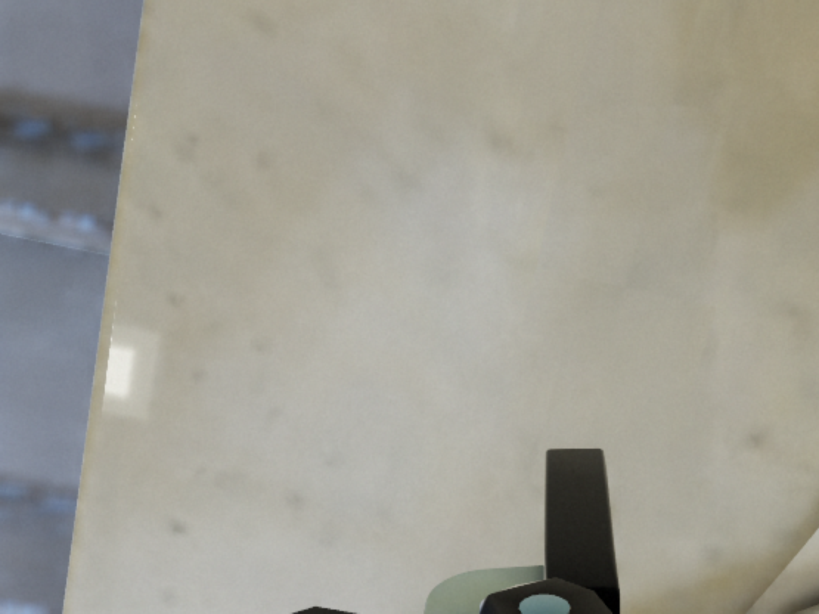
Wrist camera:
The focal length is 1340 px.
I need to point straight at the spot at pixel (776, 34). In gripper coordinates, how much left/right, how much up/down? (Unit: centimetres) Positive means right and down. [0.6, -5.4]
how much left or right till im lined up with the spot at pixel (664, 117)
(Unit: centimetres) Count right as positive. -1.2
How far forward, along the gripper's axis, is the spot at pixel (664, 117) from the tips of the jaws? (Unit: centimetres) 6.4
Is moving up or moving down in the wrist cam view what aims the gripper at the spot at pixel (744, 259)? up
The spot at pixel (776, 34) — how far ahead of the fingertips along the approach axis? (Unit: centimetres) 6.3
